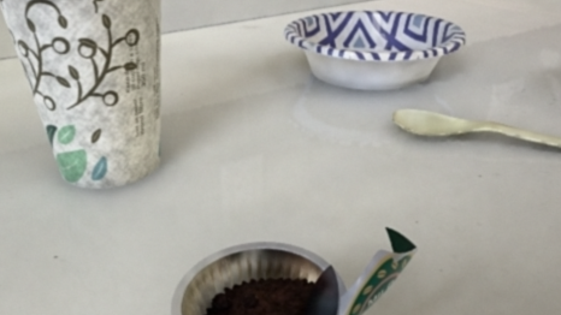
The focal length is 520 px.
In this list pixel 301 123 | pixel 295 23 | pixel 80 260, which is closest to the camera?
pixel 80 260

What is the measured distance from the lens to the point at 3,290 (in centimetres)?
21.5

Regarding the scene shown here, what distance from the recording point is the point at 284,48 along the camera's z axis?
0.540 m

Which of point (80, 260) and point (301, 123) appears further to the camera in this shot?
point (301, 123)

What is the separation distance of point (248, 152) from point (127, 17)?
0.118 meters

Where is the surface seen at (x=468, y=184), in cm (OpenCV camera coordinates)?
(10.2, 1.4, 29.4)

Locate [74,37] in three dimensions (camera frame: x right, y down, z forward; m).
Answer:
(-0.098, -0.057, 0.239)

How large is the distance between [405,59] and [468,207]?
150 millimetres

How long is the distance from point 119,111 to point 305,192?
0.108 metres

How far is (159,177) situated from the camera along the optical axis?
30.1cm

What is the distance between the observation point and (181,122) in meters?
0.373

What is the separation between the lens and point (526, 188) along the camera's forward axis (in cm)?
29.0

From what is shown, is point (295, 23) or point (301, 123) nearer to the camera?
point (301, 123)

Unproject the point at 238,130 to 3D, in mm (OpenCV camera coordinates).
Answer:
(-30, -19, 359)

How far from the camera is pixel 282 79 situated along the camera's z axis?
452mm

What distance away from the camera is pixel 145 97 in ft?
0.908

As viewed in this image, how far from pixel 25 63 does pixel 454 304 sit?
0.228 metres

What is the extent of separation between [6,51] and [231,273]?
466 mm

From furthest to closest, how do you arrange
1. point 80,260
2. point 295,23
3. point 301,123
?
point 295,23
point 301,123
point 80,260

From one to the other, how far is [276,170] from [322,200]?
0.041 metres

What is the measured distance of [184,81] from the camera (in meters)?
0.453

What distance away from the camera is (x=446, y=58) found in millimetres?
502
